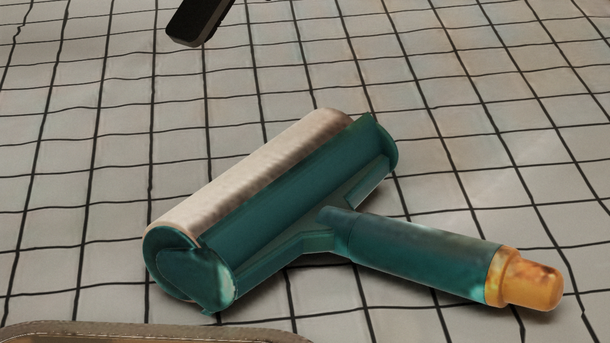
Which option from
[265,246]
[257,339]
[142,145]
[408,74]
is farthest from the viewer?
[408,74]

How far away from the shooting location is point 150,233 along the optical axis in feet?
2.17

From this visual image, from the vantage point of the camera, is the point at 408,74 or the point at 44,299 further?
the point at 408,74

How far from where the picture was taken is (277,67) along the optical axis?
945 millimetres

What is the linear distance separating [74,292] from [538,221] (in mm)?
267

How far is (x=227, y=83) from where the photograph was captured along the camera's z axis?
92.5 centimetres

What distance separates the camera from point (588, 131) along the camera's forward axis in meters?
0.82

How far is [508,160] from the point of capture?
796mm

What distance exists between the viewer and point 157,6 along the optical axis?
107.6cm

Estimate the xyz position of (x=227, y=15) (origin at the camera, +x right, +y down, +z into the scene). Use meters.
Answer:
(-0.065, -0.130, 1.050)

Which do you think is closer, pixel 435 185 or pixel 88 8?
pixel 435 185

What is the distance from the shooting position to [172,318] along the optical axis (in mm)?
662

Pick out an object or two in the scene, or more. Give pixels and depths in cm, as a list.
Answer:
- lint roller (289, 193): 68.9 cm

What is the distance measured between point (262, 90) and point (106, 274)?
254 mm

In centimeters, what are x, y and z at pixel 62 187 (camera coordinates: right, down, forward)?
(-15.3, 1.0, 79.7)

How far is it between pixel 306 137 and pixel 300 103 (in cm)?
15.9

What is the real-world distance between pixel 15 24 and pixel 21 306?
437mm

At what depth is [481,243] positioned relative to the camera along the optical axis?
2.131 ft
